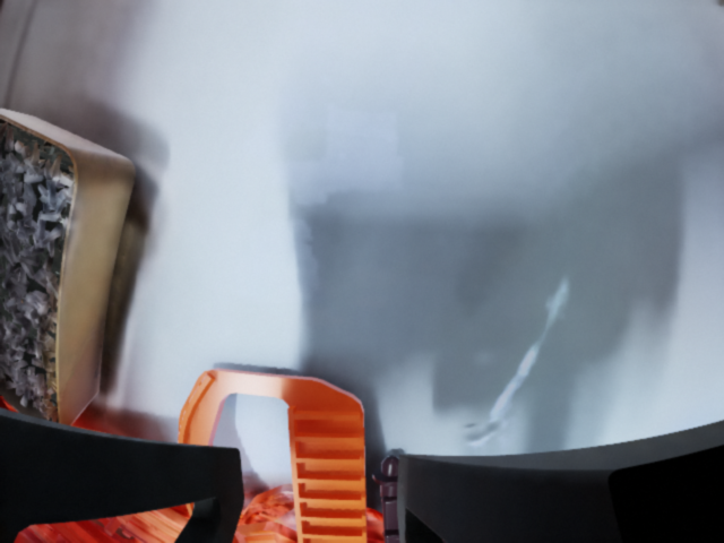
What distance is pixel (561, 122) from the camera at? Give it in centimeters. No need to be exact. Answer in JSON. -> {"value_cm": 8}
Checking: how far is pixel (545, 33) from my camera right now? Give it in centimeters. No need to be exact. Answer in JSON. -> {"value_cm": 7}
At what distance from the camera does pixel (342, 197) appear? Give it in centimeters. No need to be exact. Answer in JSON. -> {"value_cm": 9}
What is the Euclidean distance between pixel (561, 122) and pixel (594, 141)? Give it in centimeters. No need to be exact. Answer in JSON. -> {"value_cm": 1}
